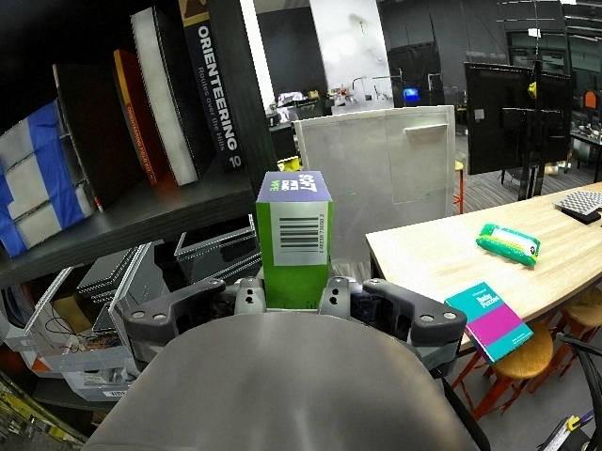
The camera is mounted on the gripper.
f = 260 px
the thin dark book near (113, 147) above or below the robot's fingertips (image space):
above
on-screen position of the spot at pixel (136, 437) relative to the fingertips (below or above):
below
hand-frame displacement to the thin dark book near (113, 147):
29.4 centimeters left, 13.7 centimeters up and 16.8 centimeters forward
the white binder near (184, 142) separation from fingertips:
20.4 centimeters
